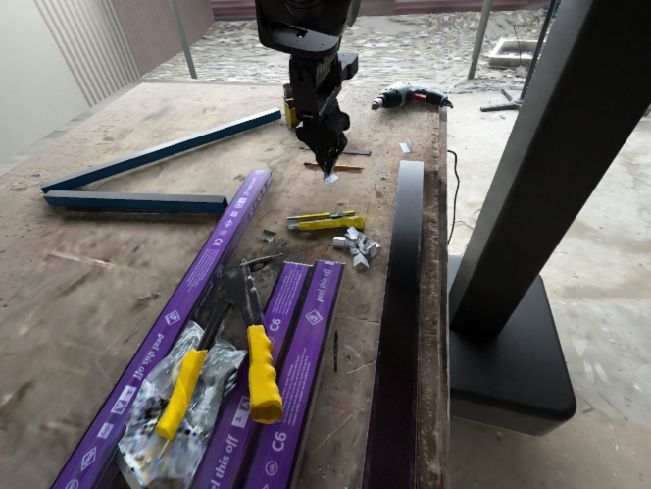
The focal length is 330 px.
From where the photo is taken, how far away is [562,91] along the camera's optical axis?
577 mm

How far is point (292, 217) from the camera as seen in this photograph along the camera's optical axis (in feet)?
2.18

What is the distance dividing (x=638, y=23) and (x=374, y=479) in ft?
2.28

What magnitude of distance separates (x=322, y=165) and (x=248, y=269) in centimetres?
26.8

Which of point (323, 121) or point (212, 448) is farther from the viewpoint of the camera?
point (323, 121)

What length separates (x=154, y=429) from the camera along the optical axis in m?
0.37

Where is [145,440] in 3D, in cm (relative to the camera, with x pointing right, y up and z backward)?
(-20.9, -22.6, -36.3)

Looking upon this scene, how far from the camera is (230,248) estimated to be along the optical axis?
60.1 cm

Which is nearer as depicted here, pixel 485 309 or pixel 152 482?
pixel 152 482

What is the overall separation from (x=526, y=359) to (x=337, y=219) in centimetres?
79.1

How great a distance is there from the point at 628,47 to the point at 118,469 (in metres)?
0.89

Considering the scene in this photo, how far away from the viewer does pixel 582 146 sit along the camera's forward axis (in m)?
0.63

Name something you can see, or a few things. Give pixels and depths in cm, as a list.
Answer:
- black metal profile [386, 457]: 35.3 cm

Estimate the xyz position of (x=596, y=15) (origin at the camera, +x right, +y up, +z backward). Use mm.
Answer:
(384, 325, -505)

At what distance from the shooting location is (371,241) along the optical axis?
0.62 m

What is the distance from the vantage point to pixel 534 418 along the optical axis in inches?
36.75

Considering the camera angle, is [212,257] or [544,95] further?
[544,95]

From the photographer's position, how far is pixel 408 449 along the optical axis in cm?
35.9
